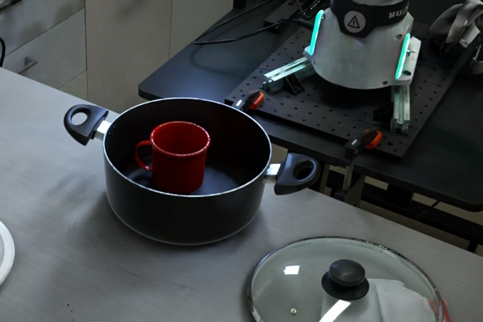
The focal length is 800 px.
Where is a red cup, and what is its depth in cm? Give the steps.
Pixel: (181, 166)
Edges: (134, 150), (205, 162)
Apparent size = √((205 − 134)² + (162 − 150)²) = 72 px
Physical size ≈ 11.2 cm
Distance = focal length × physical size ÷ apparent size = 800 × 11.2 ÷ 72 = 124.4 cm
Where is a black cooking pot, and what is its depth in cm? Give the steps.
Pixel: (246, 144)
Edges: (105, 176), (317, 161)
Apparent size = √((317 − 105)² + (176 − 161)²) = 213 px
Physical size ≈ 29.8 cm
Distance = focal length × physical size ÷ apparent size = 800 × 29.8 ÷ 213 = 111.9 cm
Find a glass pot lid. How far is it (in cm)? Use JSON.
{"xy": [304, 314], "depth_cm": 100.0}
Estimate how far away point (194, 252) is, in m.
1.131
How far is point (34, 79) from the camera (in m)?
2.137
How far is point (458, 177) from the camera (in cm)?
119.7
